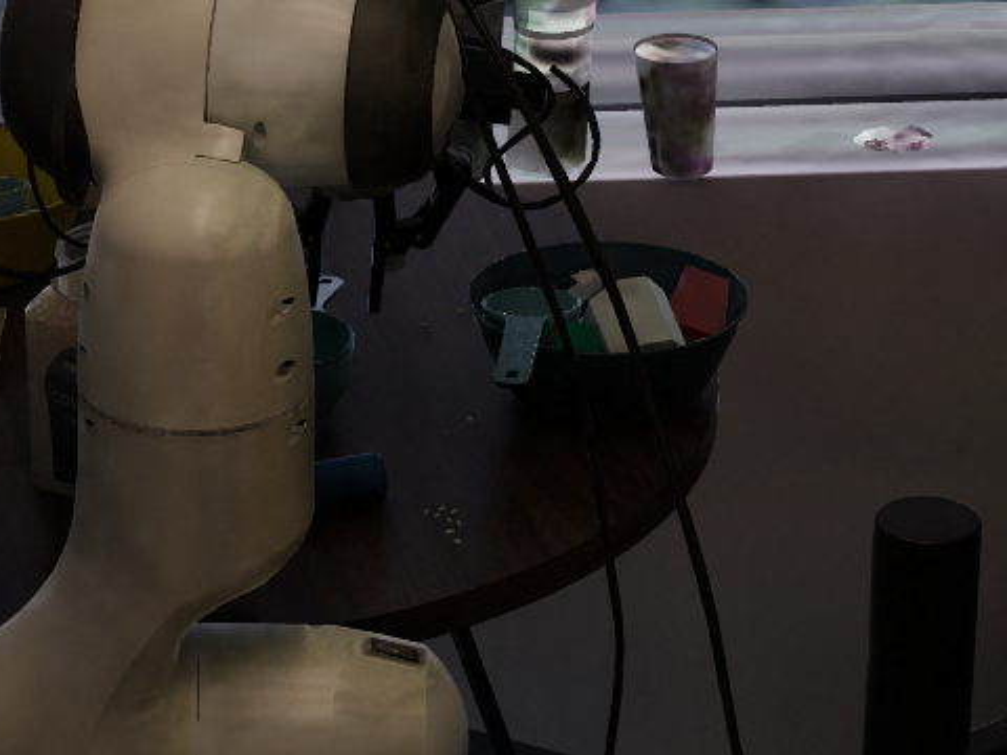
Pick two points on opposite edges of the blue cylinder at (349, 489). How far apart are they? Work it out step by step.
True span ~ 3.0 cm
Edges: (344, 457), (352, 507)
Span in pixels = sqrt((352 - 344)**2 + (507 - 457)**2) = 51 px
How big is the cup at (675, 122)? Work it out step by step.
True span ~ 11.8 cm
Edges: (675, 33), (675, 178)
Span in pixels = 178 - 33 = 145 px
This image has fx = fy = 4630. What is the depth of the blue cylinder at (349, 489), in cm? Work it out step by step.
Distance from the camera = focal length * true span / span in pixels = 4630 * 3.0 / 51 = 272.4 cm
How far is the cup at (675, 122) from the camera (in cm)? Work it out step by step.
Distance from the camera = focal length * true span / span in pixels = 4630 * 11.8 / 145 = 376.8 cm
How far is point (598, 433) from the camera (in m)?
2.87
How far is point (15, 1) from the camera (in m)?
2.13
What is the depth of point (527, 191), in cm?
373.4
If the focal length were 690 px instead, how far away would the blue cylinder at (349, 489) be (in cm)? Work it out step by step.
Distance from the camera = focal length * true span / span in pixels = 690 * 3.0 / 51 = 40.6 cm
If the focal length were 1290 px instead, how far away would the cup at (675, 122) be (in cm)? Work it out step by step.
Distance from the camera = focal length * true span / span in pixels = 1290 * 11.8 / 145 = 105.0 cm
